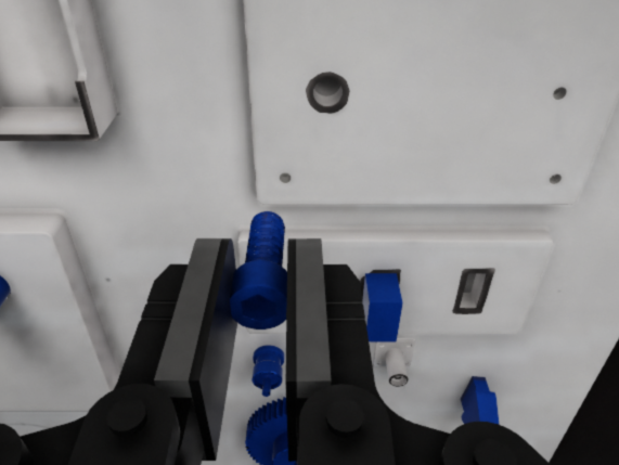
Question: How much farther than the small blue fastener @ x=267, y=283 is the small blue stepped cylinder @ x=263, y=380 from the camera?
Answer: My estimate is 12.4 centimetres.

Question: between the spot at pixel x=472, y=369 and the spot at pixel x=368, y=143 which is further from camera
Answer: My answer is the spot at pixel x=472, y=369.

Question: How much distance separates the camera from the spot at pixel x=468, y=214?
Answer: The spot at pixel x=468, y=214 sits about 19.1 centimetres away.

Question: Given the spot at pixel x=587, y=365 and the spot at pixel x=543, y=194, return the one farther from the camera.
Answer: The spot at pixel x=587, y=365 is deeper.

Question: Length of the straight line joining the small blue stepped cylinder @ x=263, y=380 and the small blue fastener @ x=267, y=283?
Answer: ~13.7 centimetres

Question: What's the range from the camera to the spot at pixel x=482, y=308?
Answer: The depth is 20.9 centimetres.

